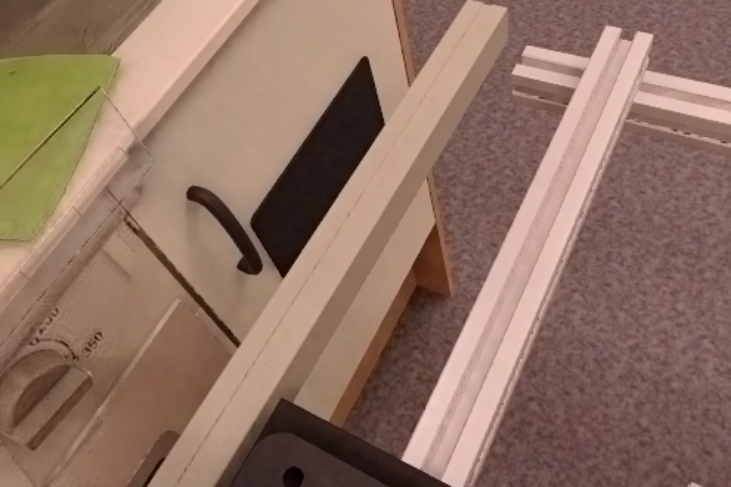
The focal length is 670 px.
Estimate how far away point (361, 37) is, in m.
0.486
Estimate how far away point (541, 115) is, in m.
1.077
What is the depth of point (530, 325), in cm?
21.4
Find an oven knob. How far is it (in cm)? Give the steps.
Position in the image: (37, 387)
Edge pixels: (7, 368), (63, 418)
Size in pixels = √((63 − 7)² + (418 − 368)²) = 75 px
Real size ≈ 3.3 cm
Depth = focal length × real size ÷ size in pixels = 670 × 3.3 ÷ 75 = 29.5 cm
